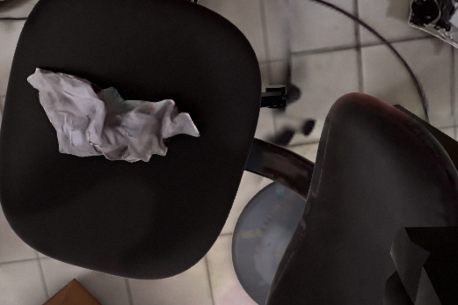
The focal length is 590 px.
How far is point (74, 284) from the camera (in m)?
1.494
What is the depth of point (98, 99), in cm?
84.5
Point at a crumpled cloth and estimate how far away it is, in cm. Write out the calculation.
Location: (87, 111)
Edge pixels: (102, 154), (117, 91)
Size in pixels = sqrt((117 - 102)**2 + (154 - 91)**2) = 65 px
Real size ~ 9.6 cm
Distance from the camera = focal length * real size / size in pixels = 590 * 9.6 / 65 = 87.1 cm
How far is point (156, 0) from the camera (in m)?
0.848
